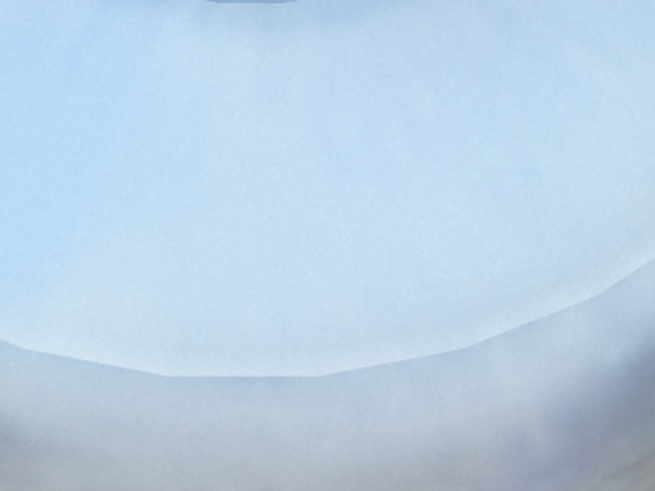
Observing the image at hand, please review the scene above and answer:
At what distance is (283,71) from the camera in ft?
0.141

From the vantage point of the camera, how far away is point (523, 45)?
1.70 inches

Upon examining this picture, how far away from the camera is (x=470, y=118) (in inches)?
1.68

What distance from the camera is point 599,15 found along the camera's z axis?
0.142ft

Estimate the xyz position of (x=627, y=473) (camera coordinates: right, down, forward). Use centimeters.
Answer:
(0.6, 0.4, 4.6)

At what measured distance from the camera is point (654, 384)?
4.3 centimetres

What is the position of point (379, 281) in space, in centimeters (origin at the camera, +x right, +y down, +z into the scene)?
(0.1, 0.1, 4.2)

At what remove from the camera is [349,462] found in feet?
0.140

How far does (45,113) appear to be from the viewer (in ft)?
0.140

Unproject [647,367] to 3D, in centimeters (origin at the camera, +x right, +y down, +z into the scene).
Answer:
(0.6, 0.2, 4.3)

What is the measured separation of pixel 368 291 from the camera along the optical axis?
0.042m

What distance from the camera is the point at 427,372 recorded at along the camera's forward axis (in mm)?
42
